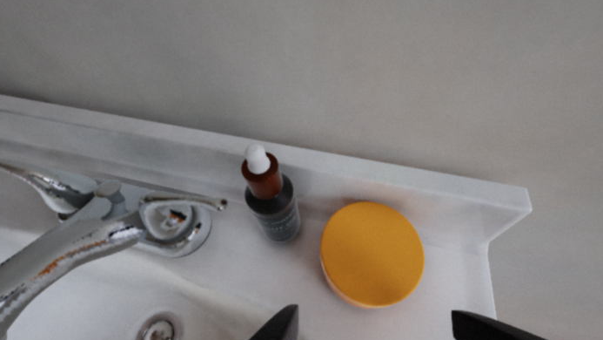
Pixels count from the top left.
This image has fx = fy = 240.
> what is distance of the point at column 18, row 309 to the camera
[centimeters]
15.2
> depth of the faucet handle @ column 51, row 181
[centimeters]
20.5
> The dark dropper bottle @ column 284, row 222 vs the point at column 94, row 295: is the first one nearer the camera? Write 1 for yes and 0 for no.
1
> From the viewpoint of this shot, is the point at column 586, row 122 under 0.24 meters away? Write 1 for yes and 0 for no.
1
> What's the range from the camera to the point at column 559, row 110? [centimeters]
12.3
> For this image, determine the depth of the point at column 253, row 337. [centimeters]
9.5
